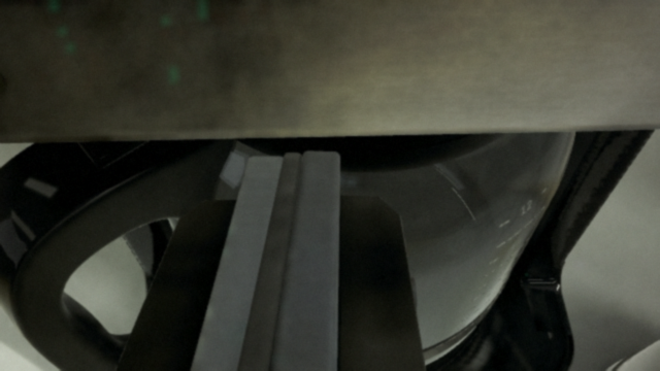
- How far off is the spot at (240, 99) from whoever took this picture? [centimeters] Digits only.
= 9
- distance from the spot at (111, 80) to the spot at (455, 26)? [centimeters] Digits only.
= 5
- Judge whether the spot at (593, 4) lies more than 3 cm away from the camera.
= yes
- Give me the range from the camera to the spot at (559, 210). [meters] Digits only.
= 0.23
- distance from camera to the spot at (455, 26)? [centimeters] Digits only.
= 8
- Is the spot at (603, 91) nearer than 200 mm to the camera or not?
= yes
